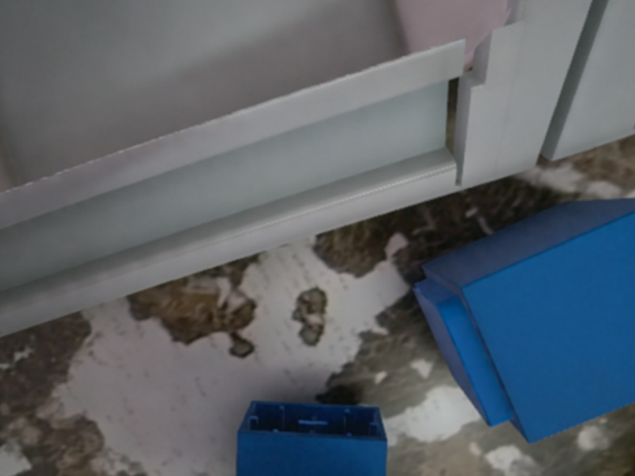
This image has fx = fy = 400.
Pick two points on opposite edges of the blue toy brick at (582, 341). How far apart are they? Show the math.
True size ≈ 4.3 cm
Endpoints: (532, 215), (611, 411)
Size in the image = sqrt((611 - 532)^2 + (411 - 215)^2) = 211 px
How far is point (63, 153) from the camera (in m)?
0.101
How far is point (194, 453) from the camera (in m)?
0.109
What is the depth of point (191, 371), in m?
0.107
